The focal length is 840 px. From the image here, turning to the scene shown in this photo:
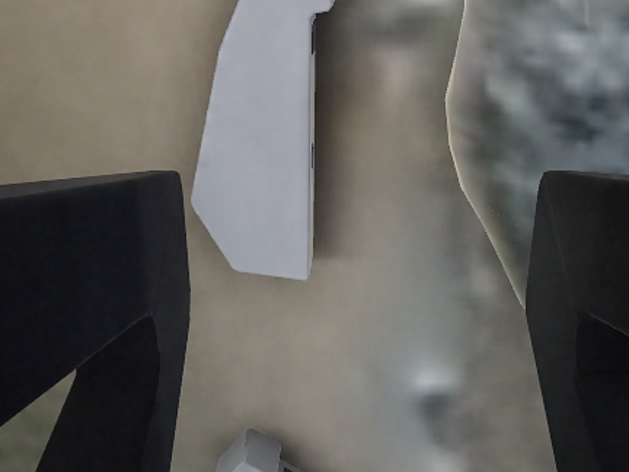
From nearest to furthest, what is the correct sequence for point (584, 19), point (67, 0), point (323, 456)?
point (584, 19)
point (67, 0)
point (323, 456)

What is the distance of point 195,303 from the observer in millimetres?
124

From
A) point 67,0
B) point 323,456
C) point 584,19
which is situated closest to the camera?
point 584,19

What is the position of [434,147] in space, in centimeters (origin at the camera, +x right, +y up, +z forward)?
(1.6, 1.2, 11.1)

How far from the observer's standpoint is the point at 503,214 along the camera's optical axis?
92mm

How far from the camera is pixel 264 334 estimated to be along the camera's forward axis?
125 mm

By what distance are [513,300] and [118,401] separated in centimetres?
7.2

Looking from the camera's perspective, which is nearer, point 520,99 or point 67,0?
point 520,99

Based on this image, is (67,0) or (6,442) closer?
(67,0)

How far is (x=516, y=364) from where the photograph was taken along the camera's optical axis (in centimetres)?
12.4

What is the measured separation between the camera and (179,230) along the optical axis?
0.236 feet

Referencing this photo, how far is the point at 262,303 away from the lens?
0.123m

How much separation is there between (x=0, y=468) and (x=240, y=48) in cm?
8.3

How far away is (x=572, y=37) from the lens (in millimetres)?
77

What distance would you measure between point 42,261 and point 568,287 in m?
0.040

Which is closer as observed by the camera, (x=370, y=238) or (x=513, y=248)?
(x=513, y=248)

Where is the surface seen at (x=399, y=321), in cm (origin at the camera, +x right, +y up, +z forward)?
(1.2, -1.2, 12.2)

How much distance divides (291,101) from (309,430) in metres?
0.055

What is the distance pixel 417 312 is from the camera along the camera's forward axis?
122 millimetres

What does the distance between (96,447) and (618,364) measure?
0.125 feet

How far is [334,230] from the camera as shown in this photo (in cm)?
11.7

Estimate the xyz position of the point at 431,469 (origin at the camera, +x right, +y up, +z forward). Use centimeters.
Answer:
(1.8, -3.6, 13.3)
